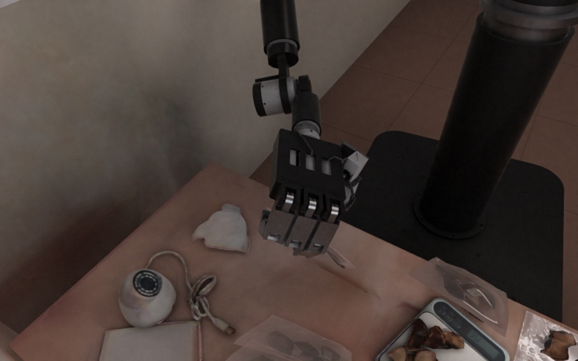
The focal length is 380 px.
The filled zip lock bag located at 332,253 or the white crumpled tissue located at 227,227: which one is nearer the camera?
The filled zip lock bag
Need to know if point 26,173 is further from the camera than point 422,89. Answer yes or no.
No
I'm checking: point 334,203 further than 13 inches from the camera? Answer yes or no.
Yes
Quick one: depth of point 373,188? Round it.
Approximately 45 inches
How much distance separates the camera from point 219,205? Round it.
Approximately 33 inches
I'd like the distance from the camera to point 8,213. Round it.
Approximately 33 inches
